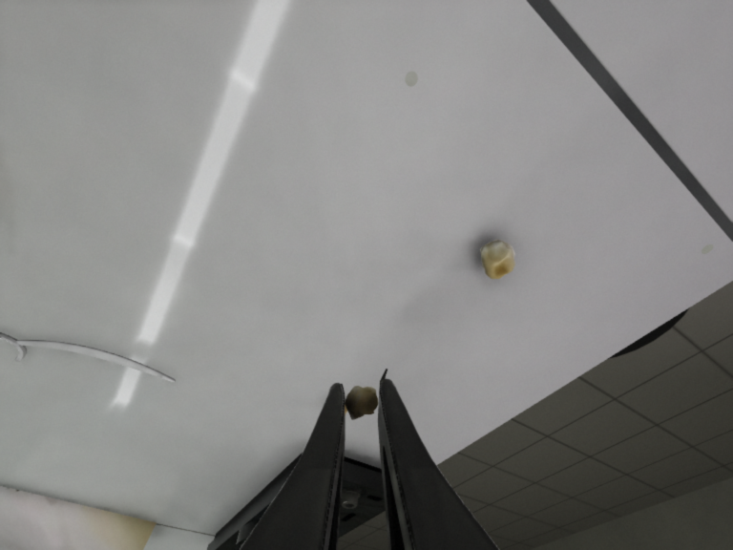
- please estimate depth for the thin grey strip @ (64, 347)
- 129 mm
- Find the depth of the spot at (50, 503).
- 212 mm
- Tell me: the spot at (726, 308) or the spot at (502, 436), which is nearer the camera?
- The spot at (726, 308)
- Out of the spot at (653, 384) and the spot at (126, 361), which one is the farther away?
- The spot at (653, 384)
